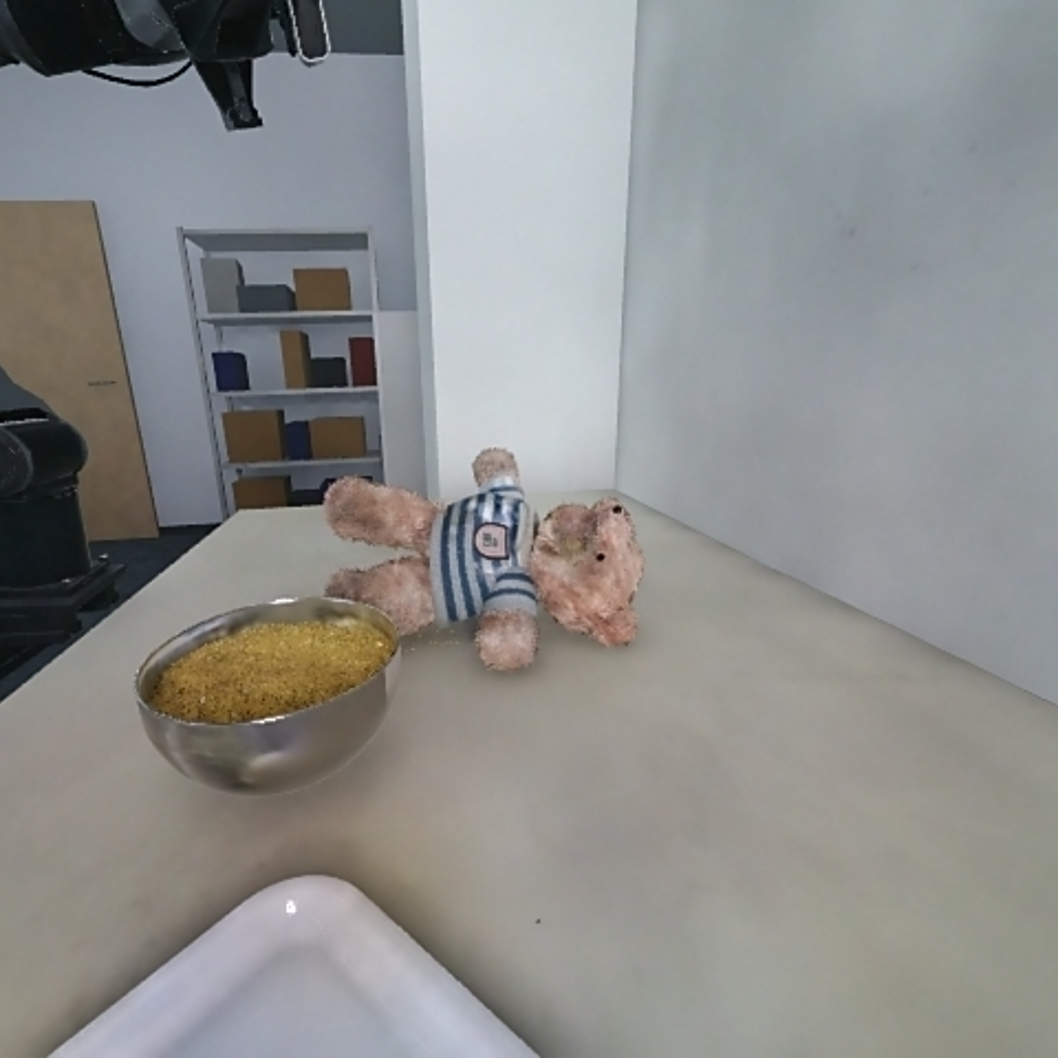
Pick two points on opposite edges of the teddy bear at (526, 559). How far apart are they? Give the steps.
Physical size ~ 21.3 cm
Opposite edges: (385, 559), (643, 559)
Size in the image = 643 - 385 = 258 px
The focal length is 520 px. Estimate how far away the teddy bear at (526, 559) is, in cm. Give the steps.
Distance from the camera = focal length * physical size / size in the image = 520 * 21.3 / 258 = 42.9 cm
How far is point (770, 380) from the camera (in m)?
0.561
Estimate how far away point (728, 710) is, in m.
0.339
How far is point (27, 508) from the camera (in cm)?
46.9
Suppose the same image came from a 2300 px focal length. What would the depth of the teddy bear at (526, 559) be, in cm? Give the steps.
Distance from the camera = focal length * physical size / size in the image = 2300 * 21.3 / 258 = 189.9 cm
